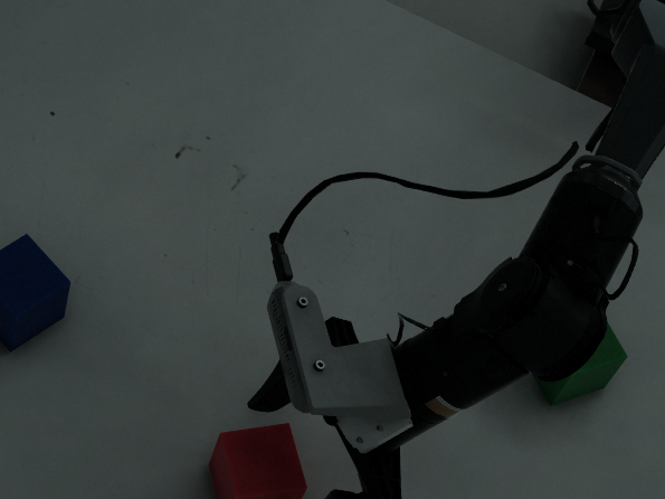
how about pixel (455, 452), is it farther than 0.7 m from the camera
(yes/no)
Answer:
yes
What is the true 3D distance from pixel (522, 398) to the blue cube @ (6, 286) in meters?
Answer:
about 0.39 m
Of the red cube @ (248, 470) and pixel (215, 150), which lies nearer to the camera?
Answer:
the red cube @ (248, 470)
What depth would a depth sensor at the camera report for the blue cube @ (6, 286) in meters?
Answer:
about 1.24 m
